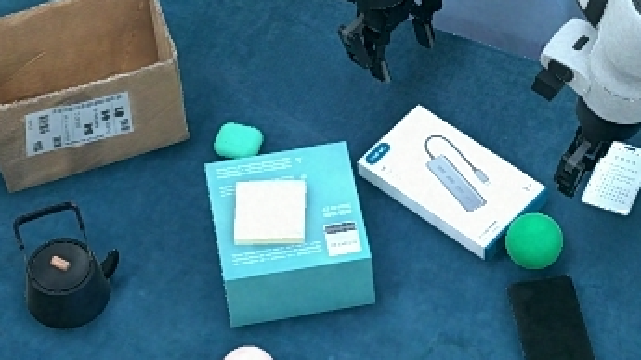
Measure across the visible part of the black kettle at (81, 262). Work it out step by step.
Actual size ≈ 10.5 cm
Edges: (26, 272), (118, 257)
Apparent size = √((118 - 26)² + (272 - 257)²) = 93 px
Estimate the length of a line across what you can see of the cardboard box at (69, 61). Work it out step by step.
Actual size ≈ 20.4 cm
Edges: (51, 0), (100, 166)
Apparent size = √((100 - 51)² + (166 - 0)²) = 173 px
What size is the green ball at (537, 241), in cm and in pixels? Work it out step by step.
Actual size ≈ 6.3 cm
Edges: (505, 241), (562, 241)
Apparent size = 562 - 505 = 57 px
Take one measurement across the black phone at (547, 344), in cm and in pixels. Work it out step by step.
Actual size ≈ 7.4 cm
Edges: (522, 352), (586, 334)
Apparent size = √((586 - 522)² + (352 - 334)²) = 66 px
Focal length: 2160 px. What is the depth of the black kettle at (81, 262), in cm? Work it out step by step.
Depth = focal length · actual size / apparent size = 2160 · 10.5 / 93 = 243.9 cm
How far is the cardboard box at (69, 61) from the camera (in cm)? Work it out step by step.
Depth = focal length · actual size / apparent size = 2160 · 20.4 / 173 = 254.7 cm
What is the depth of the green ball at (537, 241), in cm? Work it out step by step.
Depth = focal length · actual size / apparent size = 2160 · 6.3 / 57 = 238.7 cm
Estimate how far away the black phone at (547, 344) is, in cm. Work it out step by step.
Depth = focal length · actual size / apparent size = 2160 · 7.4 / 66 = 242.2 cm
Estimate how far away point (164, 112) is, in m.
2.506
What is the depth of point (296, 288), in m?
2.356
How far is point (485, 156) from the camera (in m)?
2.481
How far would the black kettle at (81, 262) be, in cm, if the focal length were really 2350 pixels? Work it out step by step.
Depth = focal length · actual size / apparent size = 2350 · 10.5 / 93 = 265.3 cm
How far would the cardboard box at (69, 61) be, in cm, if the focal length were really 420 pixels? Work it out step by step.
Depth = focal length · actual size / apparent size = 420 · 20.4 / 173 = 49.5 cm
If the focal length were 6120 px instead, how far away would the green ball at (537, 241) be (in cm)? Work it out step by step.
Depth = focal length · actual size / apparent size = 6120 · 6.3 / 57 = 676.4 cm
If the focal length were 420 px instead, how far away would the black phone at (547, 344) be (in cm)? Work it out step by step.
Depth = focal length · actual size / apparent size = 420 · 7.4 / 66 = 47.1 cm
